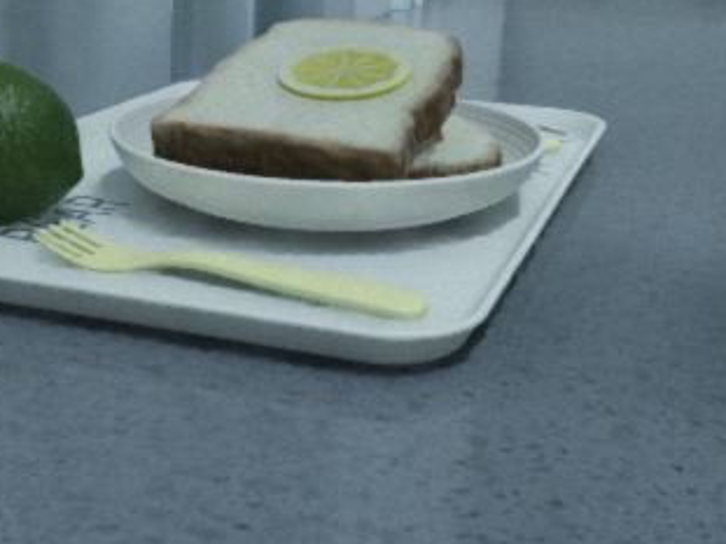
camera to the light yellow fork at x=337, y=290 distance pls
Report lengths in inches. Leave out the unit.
16.6
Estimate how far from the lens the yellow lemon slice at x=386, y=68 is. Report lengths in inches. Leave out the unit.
20.8
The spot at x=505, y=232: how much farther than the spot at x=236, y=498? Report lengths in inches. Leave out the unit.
8.3
